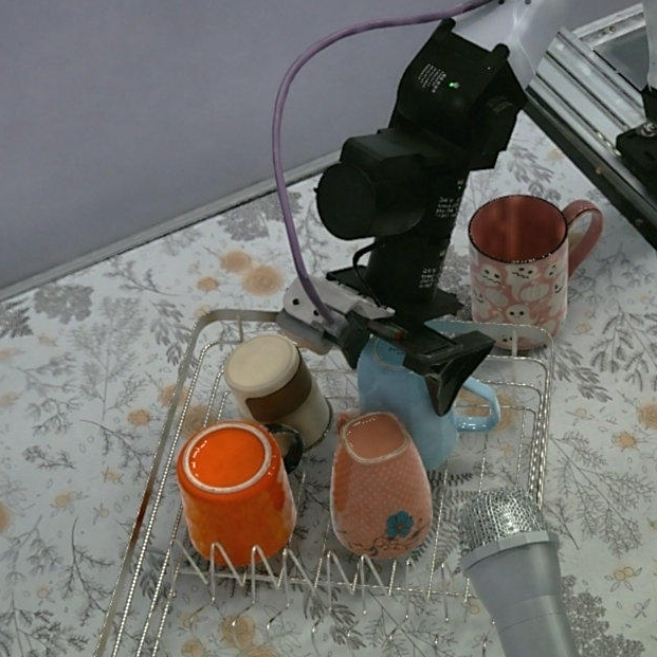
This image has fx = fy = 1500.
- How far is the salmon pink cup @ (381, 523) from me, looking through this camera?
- I'd say 1.17 meters.
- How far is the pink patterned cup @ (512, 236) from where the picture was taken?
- 1.37 meters.
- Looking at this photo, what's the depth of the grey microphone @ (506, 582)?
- It's roughly 0.72 meters from the lens.
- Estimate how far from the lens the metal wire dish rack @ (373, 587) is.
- Roughly 1.18 meters from the viewpoint.
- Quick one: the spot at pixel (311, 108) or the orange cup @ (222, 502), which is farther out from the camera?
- The spot at pixel (311, 108) is further away.
